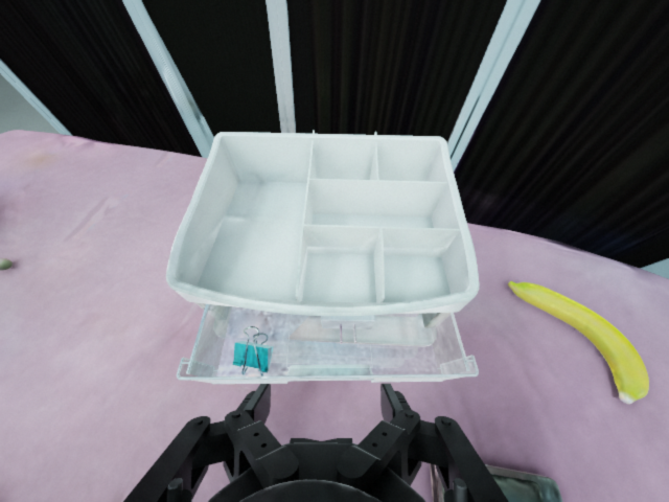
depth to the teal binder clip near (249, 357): 8 in.
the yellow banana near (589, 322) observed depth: 13 in.
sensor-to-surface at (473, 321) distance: 14 in.
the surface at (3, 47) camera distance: 25 in.
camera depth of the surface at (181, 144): 40 in.
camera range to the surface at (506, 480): 10 in.
